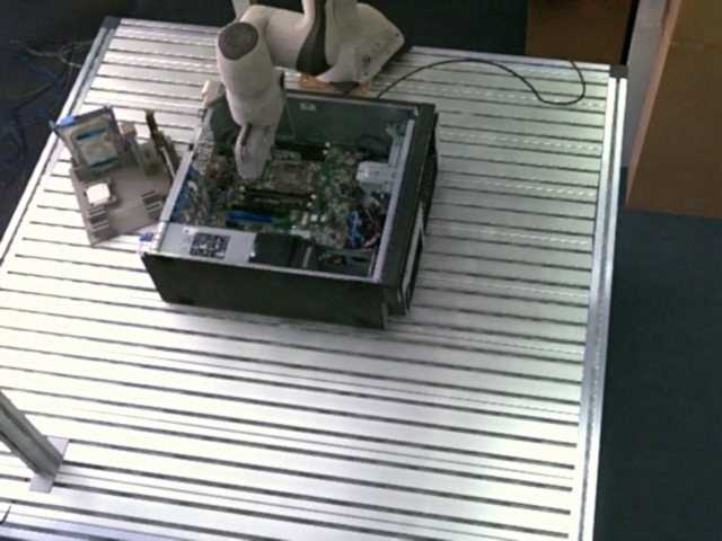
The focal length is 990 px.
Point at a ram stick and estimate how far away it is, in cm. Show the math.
Pixel: (300, 203)
Edge pixels: (243, 196), (306, 204)
Span in pixels = √((306 - 243)² + (204 - 196)²) = 64 px
True span ≈ 12.8 cm
Depth = focal length · true span / span in pixels = 990 · 12.8 / 64 = 198.0 cm
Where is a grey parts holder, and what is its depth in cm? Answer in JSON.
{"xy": [130, 202], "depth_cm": 200.4}
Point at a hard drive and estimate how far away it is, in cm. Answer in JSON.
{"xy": [100, 125], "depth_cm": 194.7}
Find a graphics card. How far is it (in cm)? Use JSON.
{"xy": [156, 136], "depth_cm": 203.8}
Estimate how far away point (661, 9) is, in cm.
250.9
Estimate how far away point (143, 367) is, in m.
1.82
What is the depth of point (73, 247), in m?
1.96
